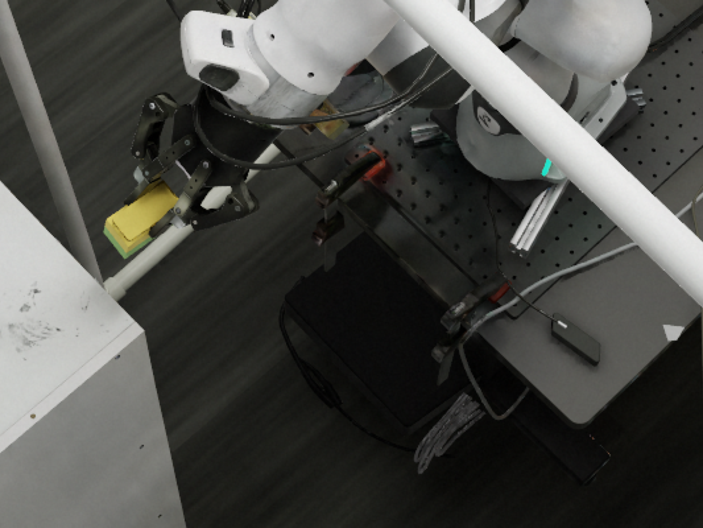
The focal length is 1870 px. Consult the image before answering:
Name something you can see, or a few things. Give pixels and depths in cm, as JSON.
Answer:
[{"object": "black hub", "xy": [582, 342], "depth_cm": 228.0}]

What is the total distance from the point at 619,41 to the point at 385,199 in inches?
18.96

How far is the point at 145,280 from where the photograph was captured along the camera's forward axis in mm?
3274

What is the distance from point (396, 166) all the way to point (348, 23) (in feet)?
2.925

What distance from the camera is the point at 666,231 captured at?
1324mm

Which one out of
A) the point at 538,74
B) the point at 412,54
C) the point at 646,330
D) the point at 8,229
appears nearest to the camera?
the point at 412,54

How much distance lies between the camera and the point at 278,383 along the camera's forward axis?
10.534 ft

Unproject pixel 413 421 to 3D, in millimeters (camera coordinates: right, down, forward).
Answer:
(100, 255, 3036)

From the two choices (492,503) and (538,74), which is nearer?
(538,74)

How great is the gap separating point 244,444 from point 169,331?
0.241 meters

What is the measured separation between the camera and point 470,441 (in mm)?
3182

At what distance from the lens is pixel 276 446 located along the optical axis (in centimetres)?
316.8

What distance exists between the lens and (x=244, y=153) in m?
1.584

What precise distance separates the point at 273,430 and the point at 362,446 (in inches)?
5.99

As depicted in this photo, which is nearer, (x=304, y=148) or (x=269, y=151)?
(x=304, y=148)

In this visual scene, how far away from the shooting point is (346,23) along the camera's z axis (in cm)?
148.4

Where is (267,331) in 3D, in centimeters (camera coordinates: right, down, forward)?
(-14.6, 11.8, 324.5)

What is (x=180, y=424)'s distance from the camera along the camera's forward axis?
10.426 ft
